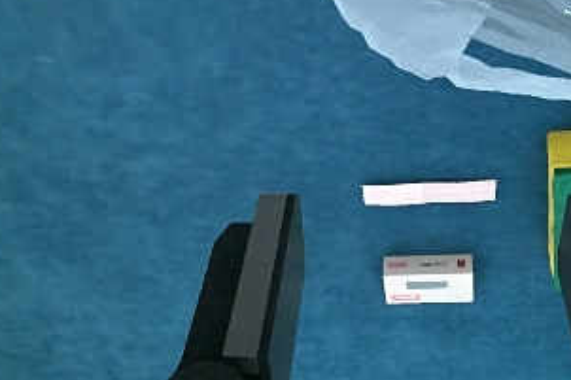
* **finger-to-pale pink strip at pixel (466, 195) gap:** 30.6 cm
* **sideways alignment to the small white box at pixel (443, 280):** Right: 2.3 cm
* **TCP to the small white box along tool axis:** 22.3 cm
